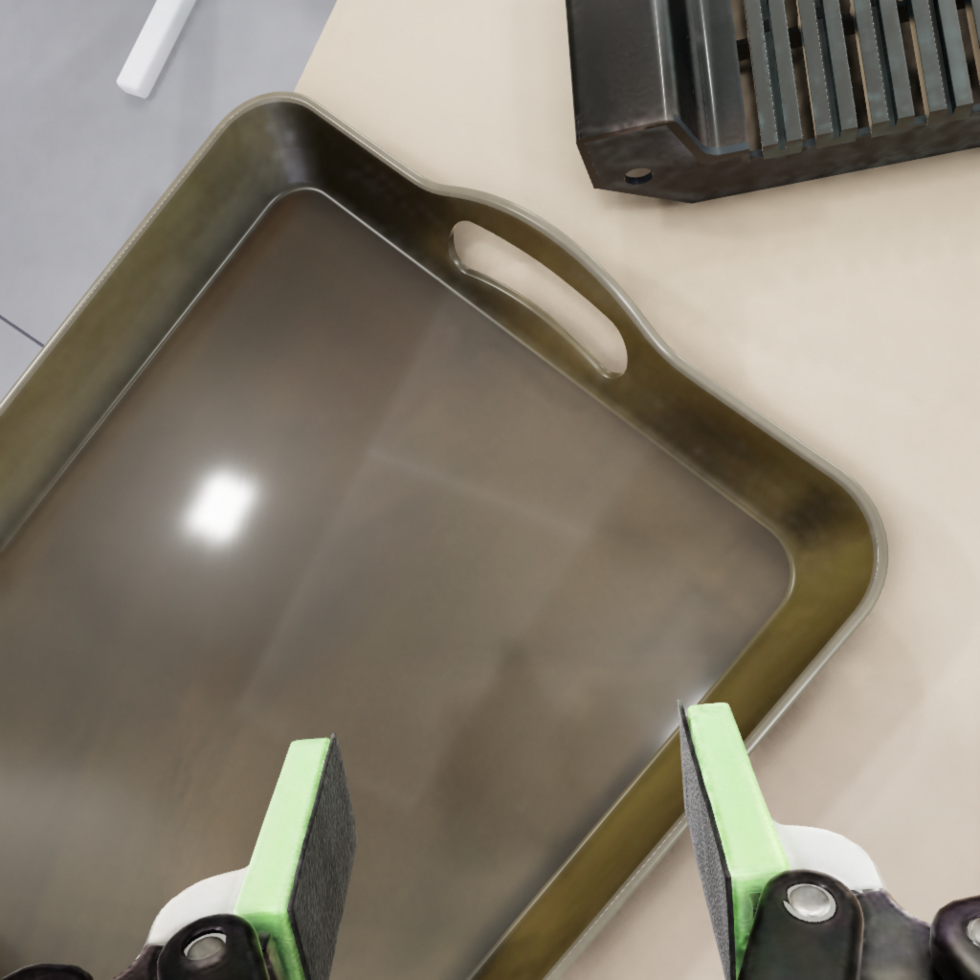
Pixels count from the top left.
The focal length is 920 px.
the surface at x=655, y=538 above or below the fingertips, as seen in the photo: above
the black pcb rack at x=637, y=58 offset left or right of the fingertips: 3.6 centimeters to the right
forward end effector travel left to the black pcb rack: 17.2 centimeters
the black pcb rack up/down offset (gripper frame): 11.9 centimeters up
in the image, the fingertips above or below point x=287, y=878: above
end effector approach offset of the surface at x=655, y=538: 13.7 centimeters
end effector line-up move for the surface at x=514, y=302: 0.0 centimeters to the right, 4.4 centimeters up
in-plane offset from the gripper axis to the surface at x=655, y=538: 4.6 centimeters to the right, 2.2 centimeters down
